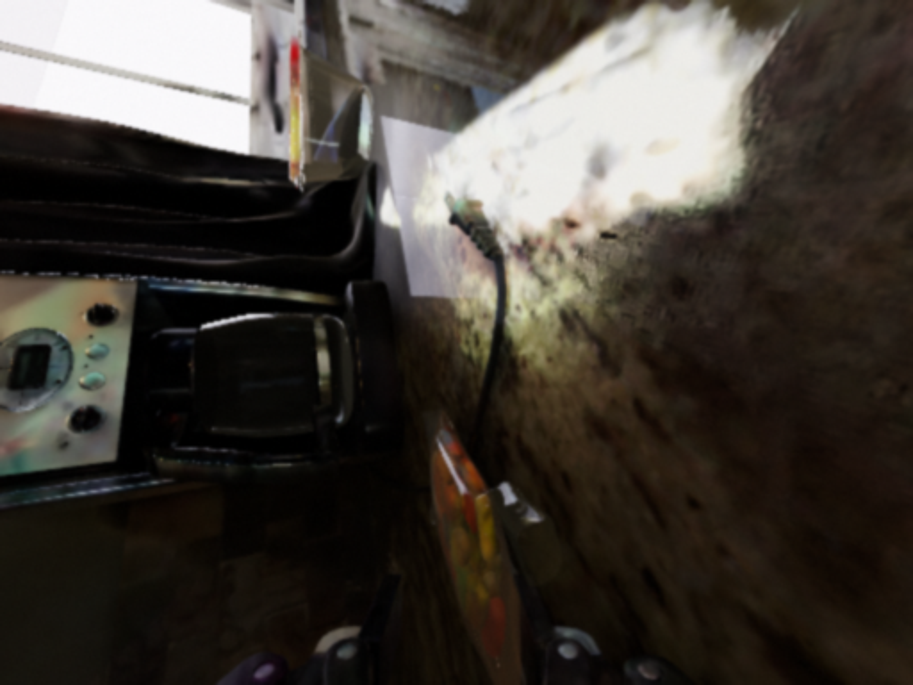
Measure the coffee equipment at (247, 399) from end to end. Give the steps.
Actual size ≈ 15.9 cm
Opposite edges: (247, 316), (247, 483)
Size in the image = 483 − 316 = 167 px
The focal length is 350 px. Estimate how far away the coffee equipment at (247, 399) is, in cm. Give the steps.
Depth = focal length × actual size ÷ size in the image = 350 × 15.9 ÷ 167 = 33.3 cm
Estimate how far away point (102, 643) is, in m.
0.382
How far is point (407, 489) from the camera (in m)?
0.338
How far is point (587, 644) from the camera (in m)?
0.101
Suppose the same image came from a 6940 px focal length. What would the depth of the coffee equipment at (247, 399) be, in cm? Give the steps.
Depth = focal length × actual size ÷ size in the image = 6940 × 15.9 ÷ 167 = 660.8 cm
